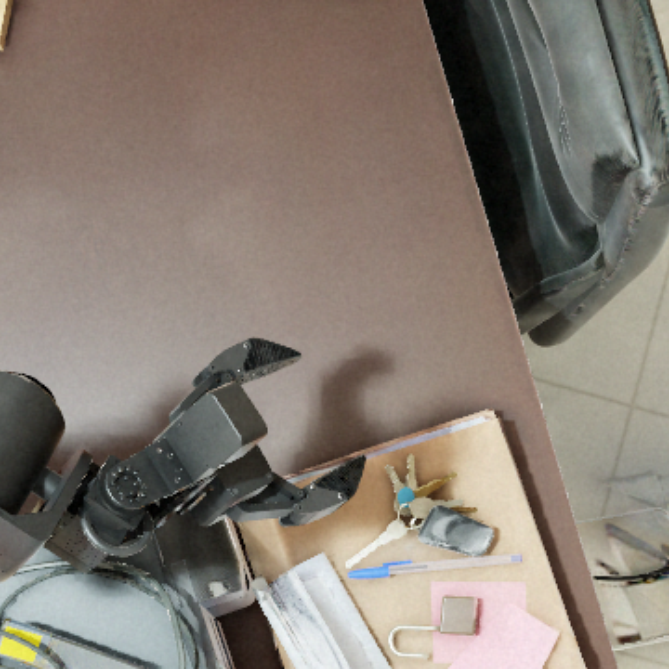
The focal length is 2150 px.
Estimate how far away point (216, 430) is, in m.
1.522
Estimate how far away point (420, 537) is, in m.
1.877
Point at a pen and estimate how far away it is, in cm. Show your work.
Position in the image: (415, 567)
Endpoints: (388, 569), (521, 557)
Size in the image = sqrt((521 - 388)^2 + (569 - 557)^2) = 134 px
Physical size: about 11.7 cm
Distance = focal length * physical size / size in the image = 2150 * 11.7 / 134 = 187.7 cm
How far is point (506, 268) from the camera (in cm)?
215.7
